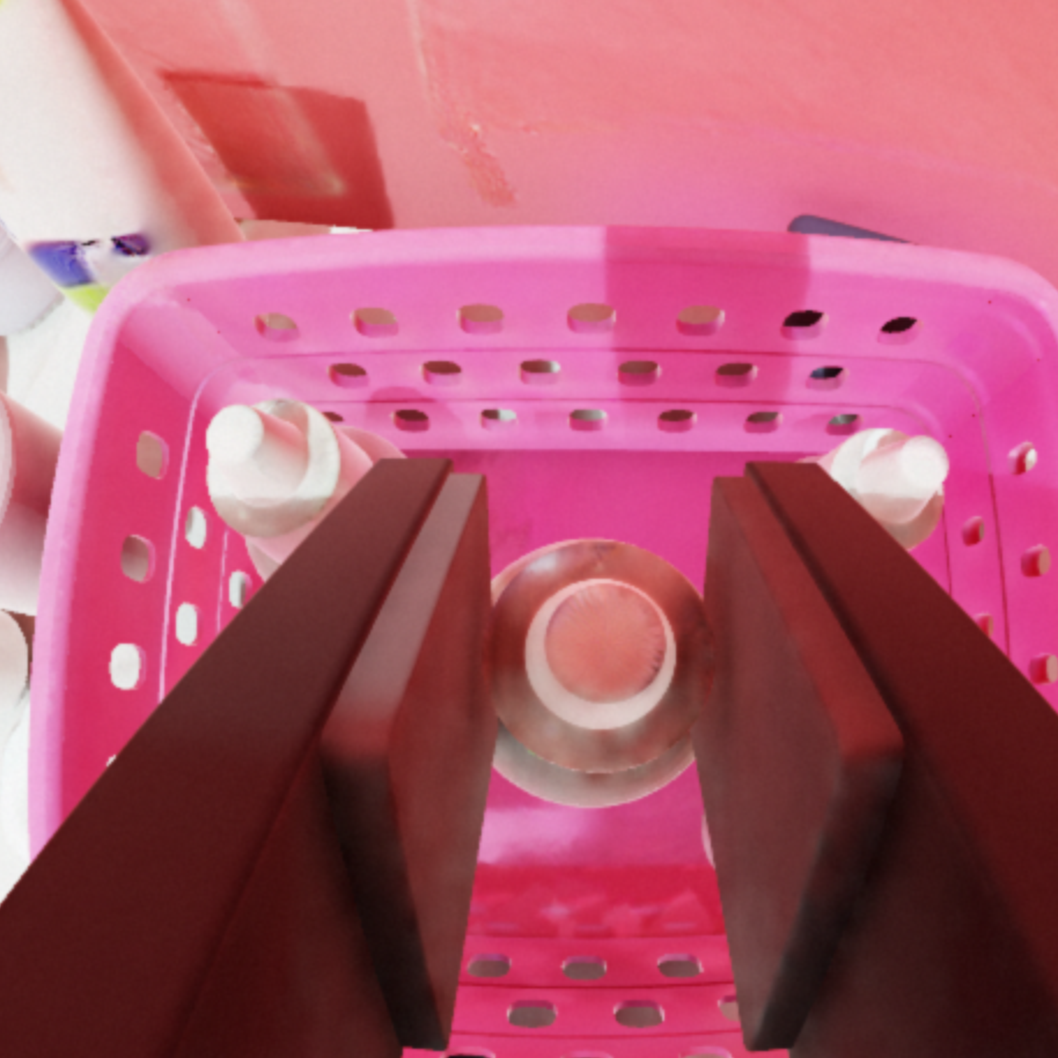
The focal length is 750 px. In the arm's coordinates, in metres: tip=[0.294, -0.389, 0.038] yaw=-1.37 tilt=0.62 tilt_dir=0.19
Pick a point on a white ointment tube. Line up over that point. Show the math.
White ointment tube: pixel (31, 40)
Going straight down, the gripper lands at: (586, 648)
Gap right in the picture ≈ -0.071 m
Gap up in the picture ≈ 0.064 m
Picture right, in the arm's axes = (cos(yaw), sin(yaw)) = (cos(-1.37), sin(-1.37)) = (0.199, -0.980)
Picture up, in the arm's axes = (-sin(yaw), cos(yaw)) = (0.980, 0.199)
Move = gap right · picture right + gap up · picture up = -0.071 · (0.199, -0.980) + 0.064 · (0.980, 0.199) = (0.049, 0.082) m
New position = tip + move = (0.294, -0.389) + (0.049, 0.082) = (0.343, -0.307) m
Distance to move = √(0.049² + 0.082²) = 0.096 m
Lined up before the move (within 0.02 m)? 0.096 ≥ 0.02, so no
